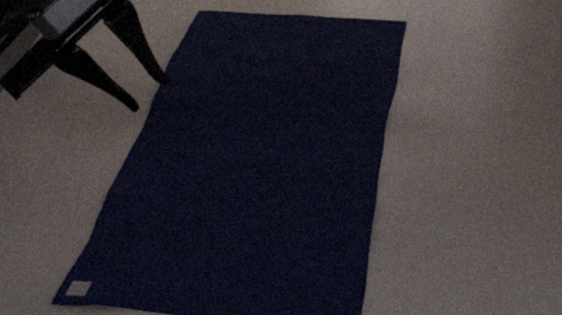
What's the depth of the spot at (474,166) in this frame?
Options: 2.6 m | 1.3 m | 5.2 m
1.3 m
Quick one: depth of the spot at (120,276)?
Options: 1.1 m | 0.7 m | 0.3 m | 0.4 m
1.1 m
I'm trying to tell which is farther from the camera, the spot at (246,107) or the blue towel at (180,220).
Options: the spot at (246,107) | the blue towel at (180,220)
the spot at (246,107)
